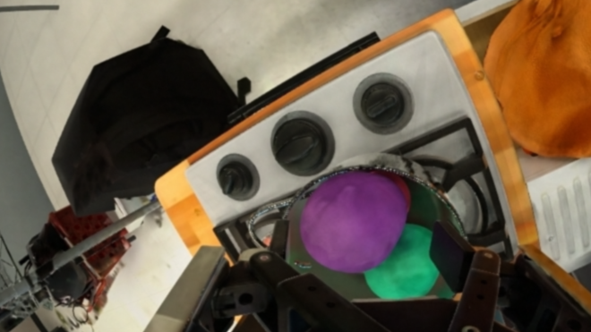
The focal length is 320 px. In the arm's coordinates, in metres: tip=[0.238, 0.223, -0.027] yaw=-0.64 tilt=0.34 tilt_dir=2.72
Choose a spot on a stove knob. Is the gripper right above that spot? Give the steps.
Stove knob: pixel (303, 142)
Spot straight below the gripper: (373, 194)
Error right in the image ≈ -0.063 m
Error up in the image ≈ 0.021 m
Image right, in the arm's axes = (cos(yaw), sin(yaw)) = (cos(-0.64), sin(-0.64)) = (0.802, -0.597)
Image up, in the arm's axes = (-sin(yaw), cos(yaw)) = (0.597, 0.802)
Move = error right · image right + error up · image up = -0.063 · (0.802, -0.597) + 0.021 · (0.597, 0.802) = (-0.038, 0.054) m
Goal = tip + move = (0.238, 0.223) + (-0.038, 0.054) = (0.200, 0.277) m
Distance to move = √((-0.038)² + 0.054²) = 0.066 m
Lined up (within 0.02 m)? 0.066 ≥ 0.02, so no
